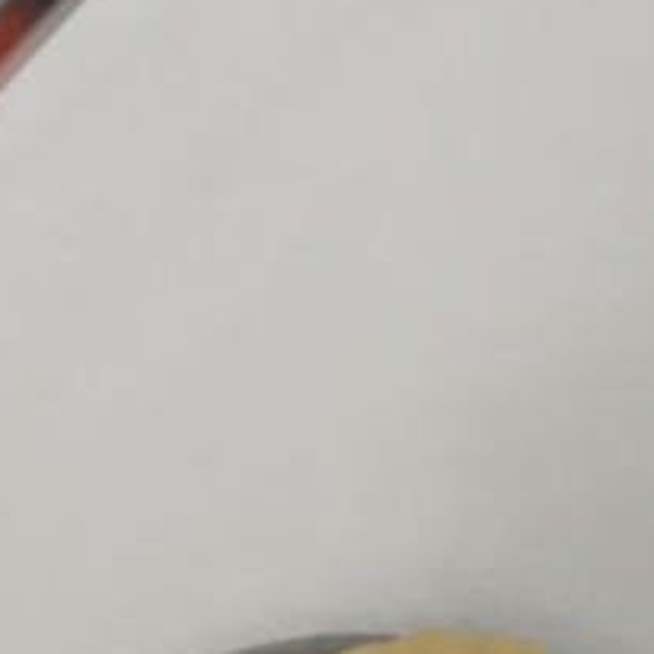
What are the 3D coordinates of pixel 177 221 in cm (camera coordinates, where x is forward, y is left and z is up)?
(14.5, 1.4, 1.0)

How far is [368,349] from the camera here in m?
0.15

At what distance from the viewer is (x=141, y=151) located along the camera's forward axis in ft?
0.47

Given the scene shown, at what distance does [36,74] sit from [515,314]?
1.93 inches

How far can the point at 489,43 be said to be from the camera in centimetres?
14.1

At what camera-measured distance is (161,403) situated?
14.8 cm

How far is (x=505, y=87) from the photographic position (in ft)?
0.47

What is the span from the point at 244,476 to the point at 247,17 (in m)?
0.04

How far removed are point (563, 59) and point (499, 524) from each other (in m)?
0.04

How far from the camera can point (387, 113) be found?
143 millimetres

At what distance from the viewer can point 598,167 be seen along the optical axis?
143mm

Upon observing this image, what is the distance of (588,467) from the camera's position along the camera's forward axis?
14.9cm

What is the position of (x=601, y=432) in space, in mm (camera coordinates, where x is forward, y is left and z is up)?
(148, -26, -10)

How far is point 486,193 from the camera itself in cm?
14.4

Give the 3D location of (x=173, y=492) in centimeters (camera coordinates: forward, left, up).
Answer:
(15.0, 1.4, -1.6)
